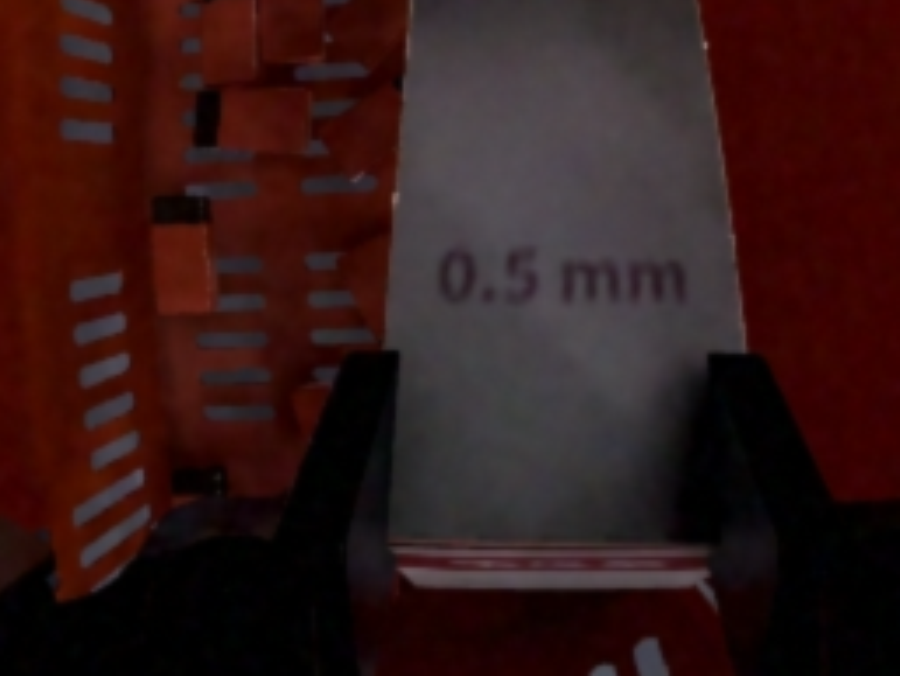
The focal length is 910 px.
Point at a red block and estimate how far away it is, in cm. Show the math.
Location: (187, 225)
Opposite edges: (179, 196), (188, 314)
Size in the image = √((188 - 179)² + (314 - 196)²) = 118 px
True size ≈ 4.3 cm
Distance from the camera = focal length × true size / size in the image = 910 × 4.3 / 118 = 33.2 cm
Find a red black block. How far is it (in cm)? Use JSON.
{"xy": [295, 8], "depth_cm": 31.4}
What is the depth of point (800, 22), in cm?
21.5
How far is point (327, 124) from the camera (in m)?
0.316
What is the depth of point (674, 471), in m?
0.094
